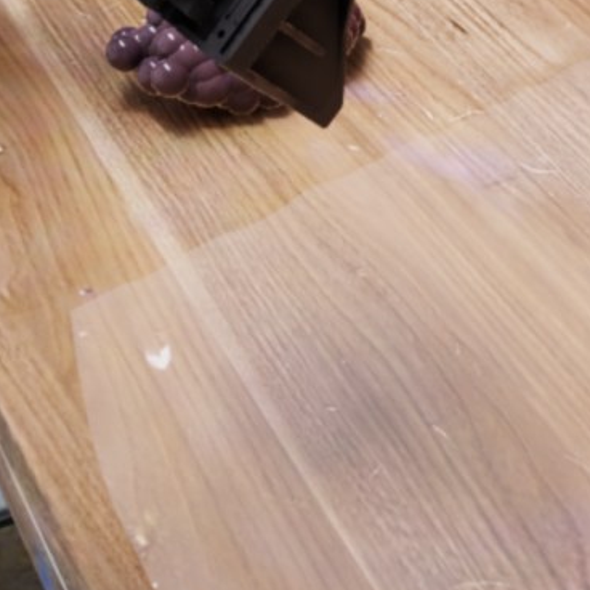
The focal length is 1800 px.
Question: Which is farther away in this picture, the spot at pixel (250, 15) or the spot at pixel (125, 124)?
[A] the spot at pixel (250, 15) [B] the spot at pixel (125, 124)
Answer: B

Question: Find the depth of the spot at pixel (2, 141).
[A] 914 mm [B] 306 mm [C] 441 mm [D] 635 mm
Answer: A

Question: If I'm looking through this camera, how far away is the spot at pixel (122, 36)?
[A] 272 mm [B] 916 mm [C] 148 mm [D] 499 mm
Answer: B

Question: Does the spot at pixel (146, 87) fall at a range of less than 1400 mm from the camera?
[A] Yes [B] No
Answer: A

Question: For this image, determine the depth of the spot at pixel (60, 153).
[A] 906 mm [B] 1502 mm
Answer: A

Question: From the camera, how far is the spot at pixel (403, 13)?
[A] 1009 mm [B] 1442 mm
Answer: A

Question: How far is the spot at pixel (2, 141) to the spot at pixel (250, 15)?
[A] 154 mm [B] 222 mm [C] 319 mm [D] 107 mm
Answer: C

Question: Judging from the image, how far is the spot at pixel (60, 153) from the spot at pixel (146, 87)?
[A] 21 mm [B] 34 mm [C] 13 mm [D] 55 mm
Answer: D

